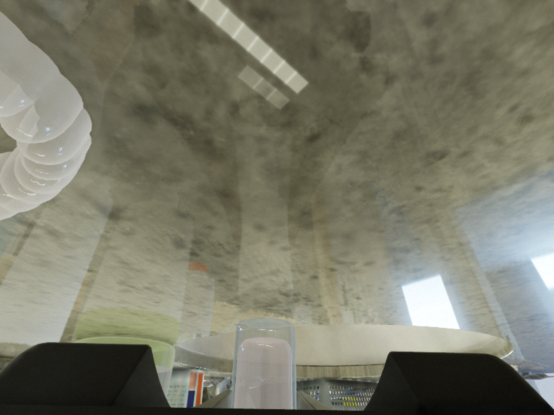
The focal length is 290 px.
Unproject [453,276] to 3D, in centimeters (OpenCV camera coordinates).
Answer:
(7.7, 3.0, 12.5)

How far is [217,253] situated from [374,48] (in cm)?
8.0

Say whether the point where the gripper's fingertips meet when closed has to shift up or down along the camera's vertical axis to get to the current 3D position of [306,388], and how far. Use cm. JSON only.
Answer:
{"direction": "down", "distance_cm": 23.6}

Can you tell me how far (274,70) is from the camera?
48 millimetres

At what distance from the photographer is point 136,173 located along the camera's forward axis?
0.224 ft

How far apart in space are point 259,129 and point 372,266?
81 mm

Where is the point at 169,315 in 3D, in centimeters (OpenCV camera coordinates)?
(-6.3, 6.4, 16.8)

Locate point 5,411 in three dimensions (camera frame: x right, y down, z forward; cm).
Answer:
(-3.2, 2.4, 3.4)

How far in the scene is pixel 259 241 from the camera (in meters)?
0.10

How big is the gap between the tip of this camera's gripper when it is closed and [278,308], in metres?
0.04

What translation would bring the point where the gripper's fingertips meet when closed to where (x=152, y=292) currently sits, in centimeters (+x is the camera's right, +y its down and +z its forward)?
(-5.2, -5.2, -0.3)

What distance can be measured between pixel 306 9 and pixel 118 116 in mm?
39

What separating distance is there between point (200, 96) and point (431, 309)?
17.5cm

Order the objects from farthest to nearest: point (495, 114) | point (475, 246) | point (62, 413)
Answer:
point (475, 246)
point (495, 114)
point (62, 413)

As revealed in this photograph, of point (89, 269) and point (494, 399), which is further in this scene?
point (89, 269)

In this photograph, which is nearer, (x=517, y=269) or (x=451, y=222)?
(x=451, y=222)

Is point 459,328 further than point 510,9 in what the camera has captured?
Yes

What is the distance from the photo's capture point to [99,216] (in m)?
0.08

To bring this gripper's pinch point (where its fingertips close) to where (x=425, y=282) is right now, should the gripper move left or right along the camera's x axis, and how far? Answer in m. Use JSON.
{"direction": "right", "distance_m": 0.076}

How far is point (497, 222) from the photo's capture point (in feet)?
0.29

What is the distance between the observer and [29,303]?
145 mm

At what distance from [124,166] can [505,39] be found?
0.08 metres

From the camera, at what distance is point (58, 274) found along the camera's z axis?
11.6 cm

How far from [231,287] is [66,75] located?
10.4cm

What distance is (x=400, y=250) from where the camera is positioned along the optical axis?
0.10m

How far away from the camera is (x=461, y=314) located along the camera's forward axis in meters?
0.18

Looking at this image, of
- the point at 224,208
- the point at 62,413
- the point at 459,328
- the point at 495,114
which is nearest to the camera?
the point at 62,413
